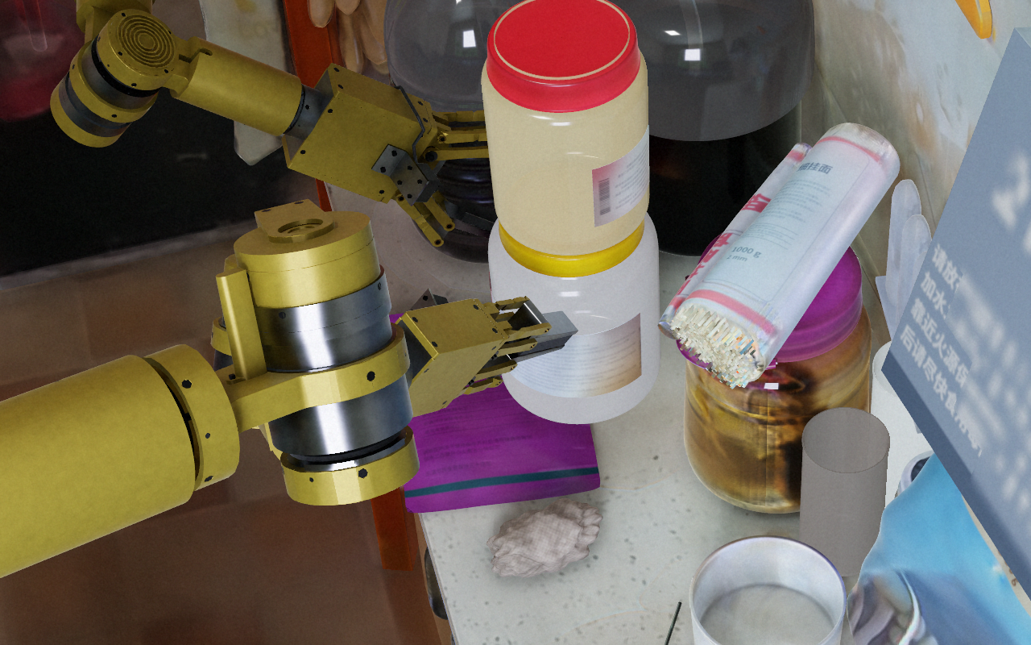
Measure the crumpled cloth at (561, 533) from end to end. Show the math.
Actual span ≈ 9.7 cm
Opposite edges: (491, 560), (602, 518)
Apparent span = √((602 − 491)² + (560 − 518)²) = 119 px
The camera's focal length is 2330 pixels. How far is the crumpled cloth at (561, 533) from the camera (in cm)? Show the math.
Depth = focal length × actual span ÷ apparent span = 2330 × 9.7 ÷ 119 = 189.9 cm
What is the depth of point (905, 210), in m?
1.782
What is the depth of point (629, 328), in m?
1.886
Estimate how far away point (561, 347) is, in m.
1.854
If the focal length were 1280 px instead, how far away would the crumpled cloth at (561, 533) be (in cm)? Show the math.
Depth = focal length × actual span ÷ apparent span = 1280 × 9.7 ÷ 119 = 104.3 cm
